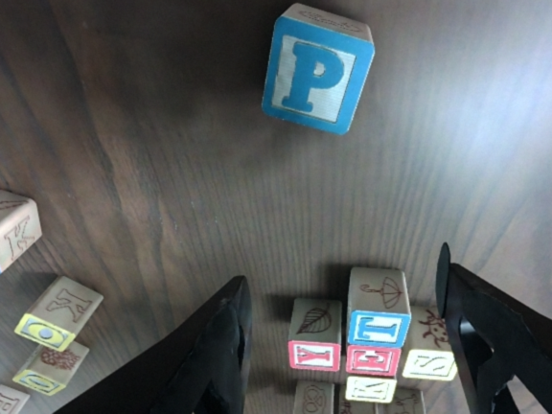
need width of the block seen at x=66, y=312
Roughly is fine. 3 centimeters
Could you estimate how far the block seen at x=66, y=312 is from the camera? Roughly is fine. 21 centimeters
